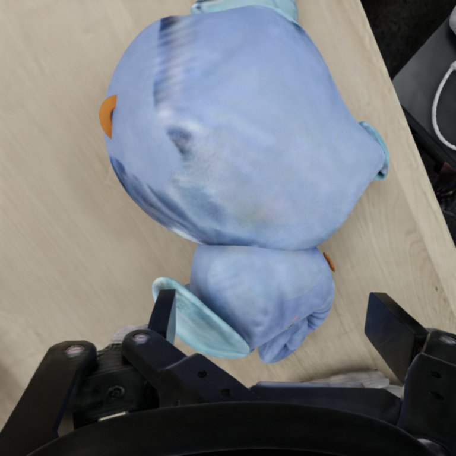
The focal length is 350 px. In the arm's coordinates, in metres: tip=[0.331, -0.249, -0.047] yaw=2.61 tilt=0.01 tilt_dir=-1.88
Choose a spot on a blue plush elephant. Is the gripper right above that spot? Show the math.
Blue plush elephant: pixel (180, 125)
Spot straight below the gripper: (261, 278)
Gap right in the picture ≈ -0.043 m
Gap up in the picture ≈ 0.078 m
Picture right, in the arm's axes = (cos(yaw), sin(yaw)) = (cos(2.61), sin(2.61)) = (-0.862, 0.507)
Picture up, in the arm's axes = (-sin(yaw), cos(yaw)) = (-0.507, -0.862)
Move = gap right · picture right + gap up · picture up = -0.043 · (-0.862, 0.507) + 0.078 · (-0.507, -0.862) = (-0.002, -0.089) m
Goal = tip + move = (0.331, -0.249) + (-0.002, -0.089) = (0.329, -0.338) m
Length of the move = √((-0.002)² + (-0.089)²) = 0.089 m
Lined up (within 0.02 m)? 0.089 ≥ 0.02, so no
